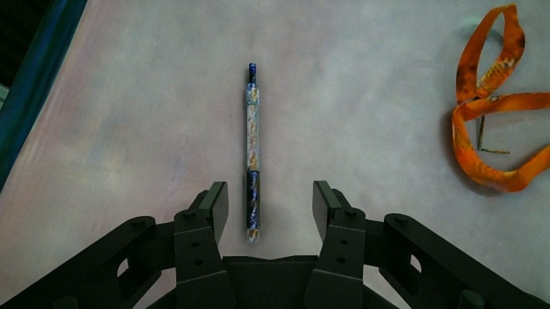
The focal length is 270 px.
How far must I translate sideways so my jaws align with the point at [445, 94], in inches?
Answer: right 5.8 in
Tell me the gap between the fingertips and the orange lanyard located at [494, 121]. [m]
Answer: 0.203 m
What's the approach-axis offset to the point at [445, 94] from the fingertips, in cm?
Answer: 8.8 cm
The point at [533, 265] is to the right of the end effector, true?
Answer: yep
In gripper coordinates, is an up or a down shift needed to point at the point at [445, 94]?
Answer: up
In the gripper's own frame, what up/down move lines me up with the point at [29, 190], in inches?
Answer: down 0.4 in
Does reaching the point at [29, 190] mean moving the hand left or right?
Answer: left
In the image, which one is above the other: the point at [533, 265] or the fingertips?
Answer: the fingertips
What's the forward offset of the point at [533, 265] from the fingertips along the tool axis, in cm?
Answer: 2.5 cm
